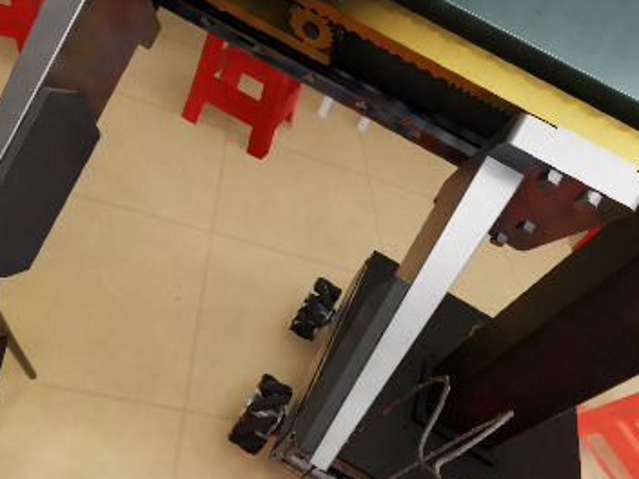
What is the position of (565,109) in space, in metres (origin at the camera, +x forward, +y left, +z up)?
(0.096, -0.043, 0.020)

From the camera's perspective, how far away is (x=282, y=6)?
111 mm

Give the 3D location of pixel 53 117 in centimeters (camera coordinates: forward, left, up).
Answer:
(9.6, 5.9, 2.4)

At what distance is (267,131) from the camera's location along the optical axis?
168.3 cm

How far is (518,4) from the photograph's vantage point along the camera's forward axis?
3.72 inches

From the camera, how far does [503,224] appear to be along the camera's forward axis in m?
0.119

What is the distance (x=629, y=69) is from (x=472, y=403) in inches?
28.90

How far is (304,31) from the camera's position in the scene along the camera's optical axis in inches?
4.14

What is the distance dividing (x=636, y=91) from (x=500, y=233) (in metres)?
0.040

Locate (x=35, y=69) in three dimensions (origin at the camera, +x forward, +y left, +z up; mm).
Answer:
(94, 60, 33)

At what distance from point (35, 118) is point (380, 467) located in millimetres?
719

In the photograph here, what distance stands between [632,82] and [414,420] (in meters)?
0.772

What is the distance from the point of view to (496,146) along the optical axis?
95mm

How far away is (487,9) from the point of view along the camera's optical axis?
3.69 inches

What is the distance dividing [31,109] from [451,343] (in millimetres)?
980

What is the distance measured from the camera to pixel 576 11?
3.74 inches

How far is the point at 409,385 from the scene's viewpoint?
828 mm

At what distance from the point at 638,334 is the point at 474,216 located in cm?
62.8
